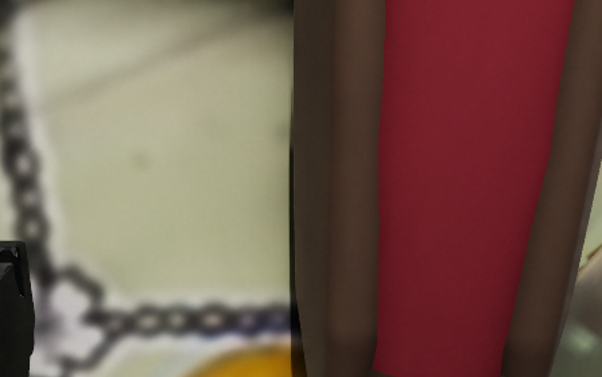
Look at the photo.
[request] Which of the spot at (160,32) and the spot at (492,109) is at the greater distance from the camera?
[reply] The spot at (160,32).
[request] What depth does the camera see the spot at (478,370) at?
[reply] ~11.0 centimeters.
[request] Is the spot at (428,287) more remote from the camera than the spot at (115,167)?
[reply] No.
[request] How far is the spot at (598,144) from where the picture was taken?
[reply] ~10.4 centimeters.
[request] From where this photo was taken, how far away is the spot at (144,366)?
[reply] ~13.7 centimeters.
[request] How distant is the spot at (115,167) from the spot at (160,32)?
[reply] ~1.5 centimeters.
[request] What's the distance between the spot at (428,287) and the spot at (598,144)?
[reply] ~1.9 centimeters.
